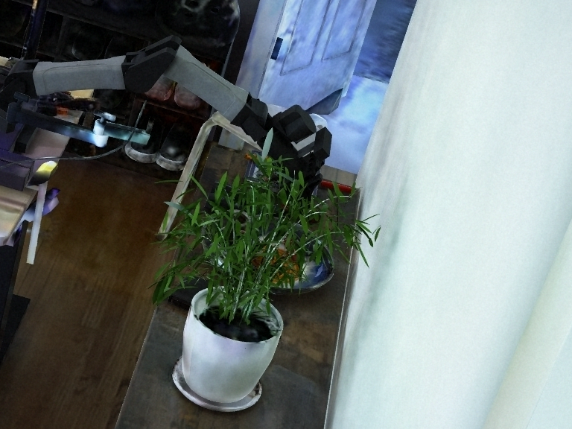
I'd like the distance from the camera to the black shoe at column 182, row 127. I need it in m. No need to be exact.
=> Its depth is about 5.1 metres.
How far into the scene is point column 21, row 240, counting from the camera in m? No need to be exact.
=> About 3.6 metres from the camera.
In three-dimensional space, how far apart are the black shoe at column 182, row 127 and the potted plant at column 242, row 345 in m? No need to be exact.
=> About 2.3 metres.
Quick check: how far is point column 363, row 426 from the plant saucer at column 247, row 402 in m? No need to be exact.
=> Around 0.5 metres.
